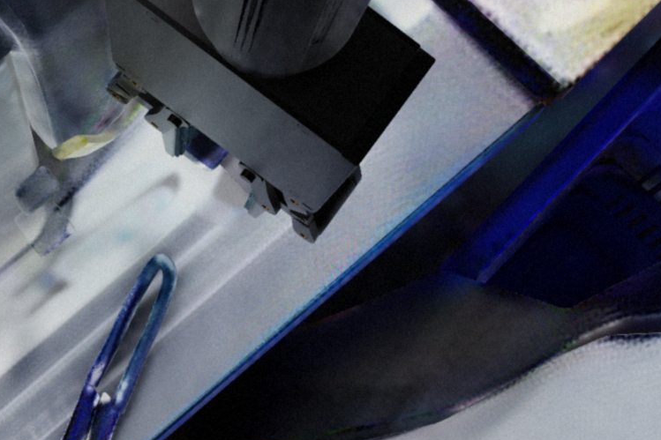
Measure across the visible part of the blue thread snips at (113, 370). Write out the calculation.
Actual span ≈ 2.4 cm
Edge pixels: (93, 362), (136, 380)
Apparent span = √((136 - 93)² + (380 - 362)²) = 47 px
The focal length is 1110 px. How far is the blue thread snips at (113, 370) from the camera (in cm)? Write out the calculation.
Distance from the camera = focal length × actual span / apparent span = 1110 × 2.4 / 47 = 56.7 cm
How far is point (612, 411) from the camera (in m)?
0.679
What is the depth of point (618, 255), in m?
0.998
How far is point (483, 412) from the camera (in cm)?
69.8
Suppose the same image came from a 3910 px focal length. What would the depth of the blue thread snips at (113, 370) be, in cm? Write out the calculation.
Distance from the camera = focal length × actual span / apparent span = 3910 × 2.4 / 47 = 199.7 cm
